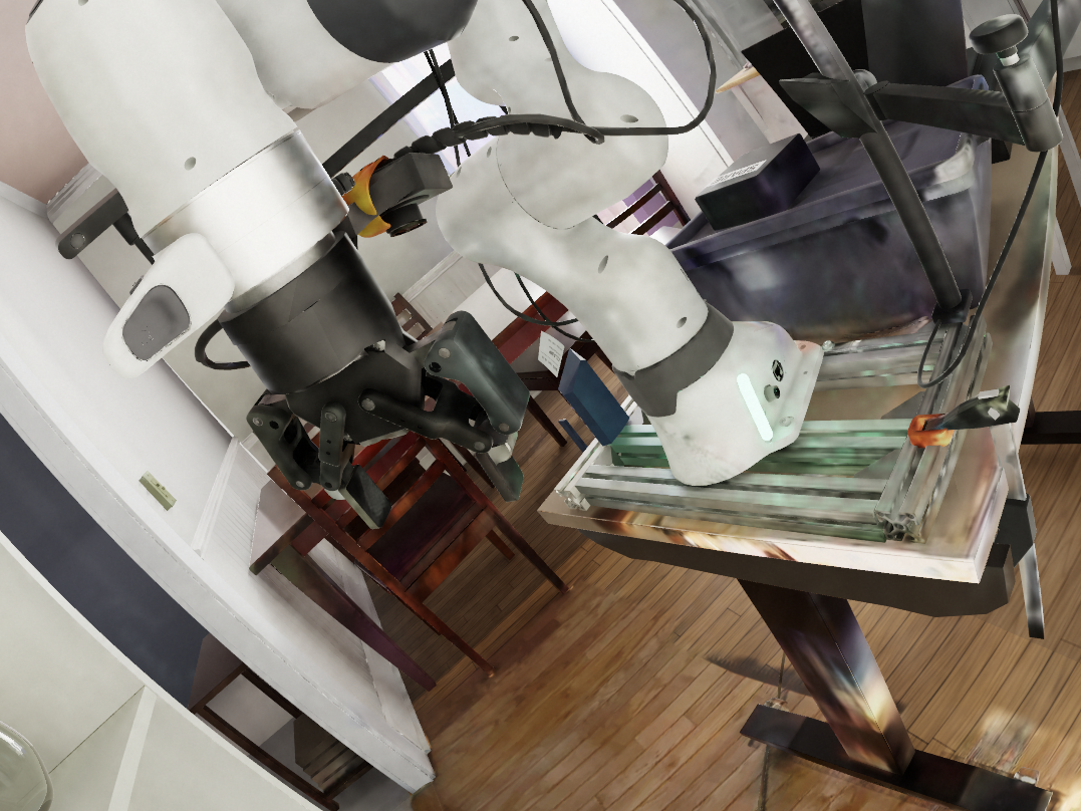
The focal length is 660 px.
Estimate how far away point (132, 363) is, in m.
0.252
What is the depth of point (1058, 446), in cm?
110.9
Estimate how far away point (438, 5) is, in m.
0.251
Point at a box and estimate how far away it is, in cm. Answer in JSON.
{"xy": [788, 175], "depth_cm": 72.9}
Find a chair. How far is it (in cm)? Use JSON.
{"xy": [429, 509], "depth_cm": 220.2}
